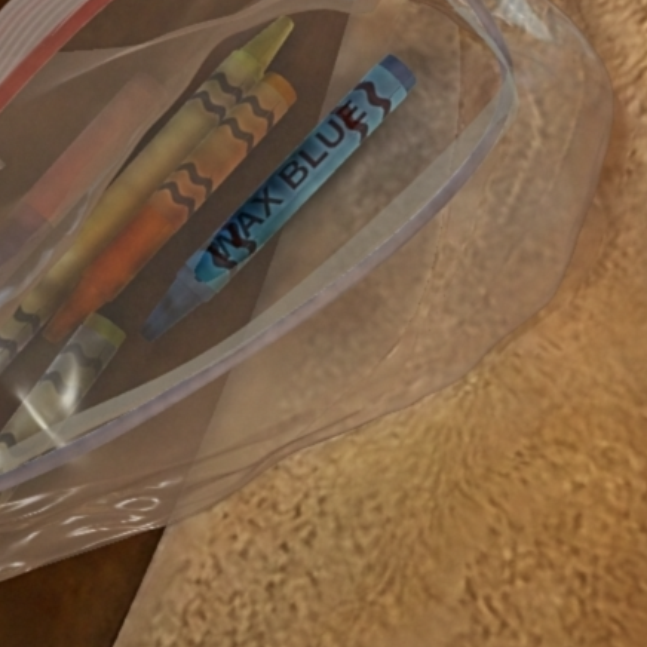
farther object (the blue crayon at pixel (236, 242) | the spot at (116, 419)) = The blue crayon at pixel (236, 242)
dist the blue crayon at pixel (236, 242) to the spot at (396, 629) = 7.2 cm
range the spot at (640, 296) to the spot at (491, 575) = 5.6 cm
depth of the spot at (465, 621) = 18.0 cm
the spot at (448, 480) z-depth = 18.6 cm
